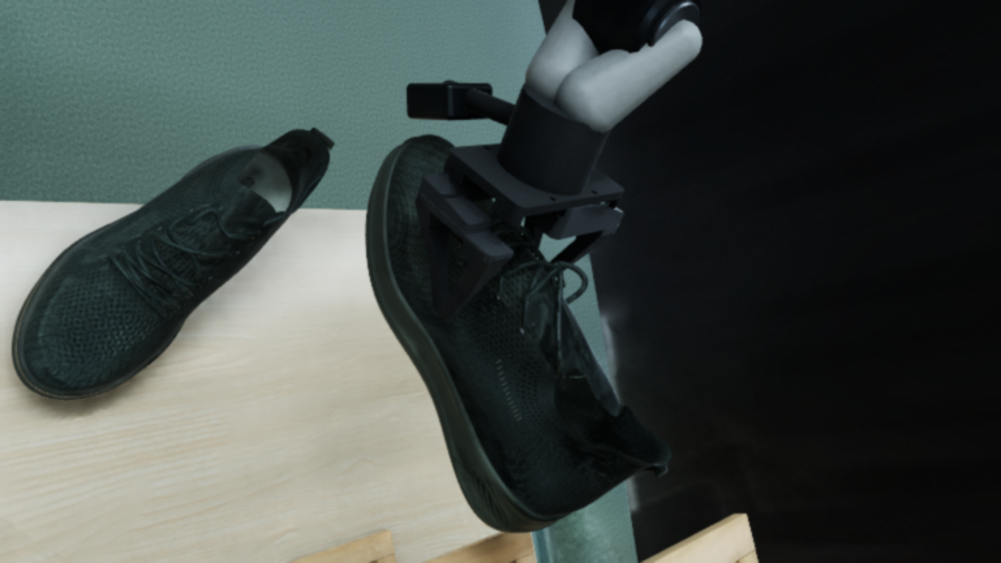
0.04 metres of clearance, enough for the black knit sneaker at pixel (55, 353)? Yes or no? no
Camera distance of the black knit sneaker at pixel (55, 353)? [meters] about 0.526 metres
Can you estimate how long the black knit sneaker at pixel (55, 353) is? [meters] about 0.260 metres
